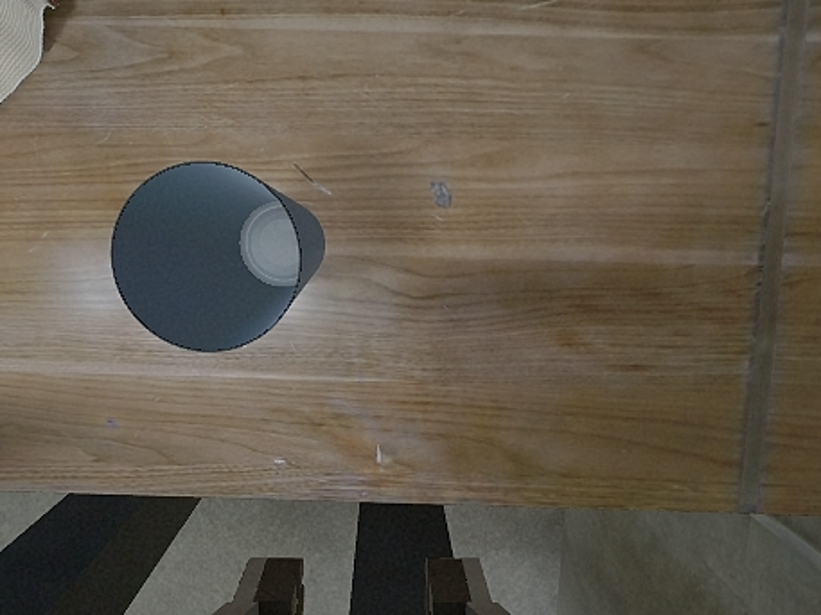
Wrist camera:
**Question:** How far is the blue cup at pixel <171, 270> from the end of the gripper fingers?
**Answer:** About 20.4 centimetres

**Question:** How much must you move, and which ways, to put your fingers on the surface at <187, 17>?
**Answer:** Left by 14.7 centimetres / up by 25.3 centimetres / forward by 27.4 centimetres

**Question:** Say whether the arm needs to shift left or right to align with the surface at <678, 497>.
**Answer:** Right

**Question:** Suppose you drive the end effector forward by 60 centimetres. Would you still come up short of the surface at <678, 497>? Write 1 for yes and 0 for no.
**Answer:** 0

